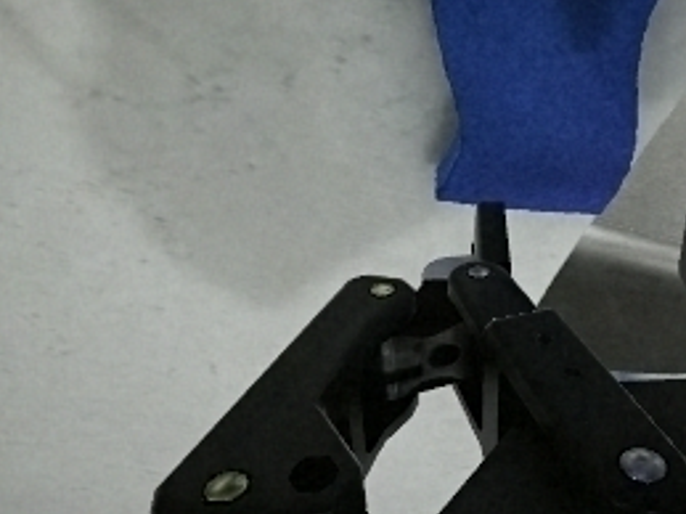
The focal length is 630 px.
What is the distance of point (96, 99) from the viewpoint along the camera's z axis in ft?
0.89

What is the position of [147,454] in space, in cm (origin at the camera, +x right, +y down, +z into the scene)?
(-12.2, 13.2, 47.7)

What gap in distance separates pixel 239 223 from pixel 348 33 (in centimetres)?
11.1

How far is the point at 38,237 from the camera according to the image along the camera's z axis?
33.2 centimetres

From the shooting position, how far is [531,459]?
8.0 centimetres

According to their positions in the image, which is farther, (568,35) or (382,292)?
(568,35)

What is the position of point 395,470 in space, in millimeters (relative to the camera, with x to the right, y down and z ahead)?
(44, 154, 466)

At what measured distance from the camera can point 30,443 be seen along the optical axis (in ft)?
1.57

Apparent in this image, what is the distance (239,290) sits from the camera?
1.122 ft

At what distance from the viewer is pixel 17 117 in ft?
0.93

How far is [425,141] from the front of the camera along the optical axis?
0.850 feet

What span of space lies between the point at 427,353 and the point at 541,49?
0.12 m

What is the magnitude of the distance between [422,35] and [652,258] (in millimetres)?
466

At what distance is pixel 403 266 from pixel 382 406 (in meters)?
0.19

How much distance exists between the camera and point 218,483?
8.0 cm
